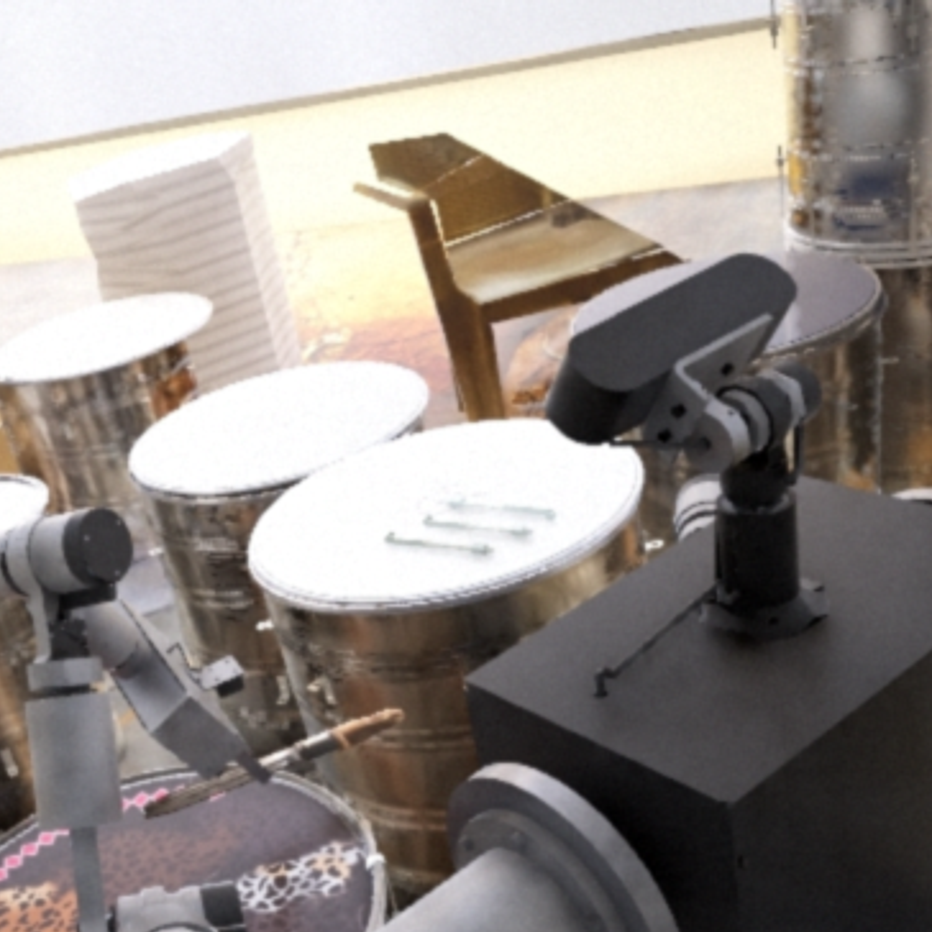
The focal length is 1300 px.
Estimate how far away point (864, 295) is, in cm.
189.1
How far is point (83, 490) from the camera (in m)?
2.705
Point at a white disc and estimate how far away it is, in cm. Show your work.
Pixel: (326, 515)
Edges: (251, 551), (642, 472)
Span in pixels = √((642 − 251)² + (551 − 472)²) = 399 px
Real span ≈ 46.9 cm
Depth = focal length × real span / span in pixels = 1300 × 46.9 / 399 = 152.8 cm
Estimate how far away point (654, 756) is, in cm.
62.6
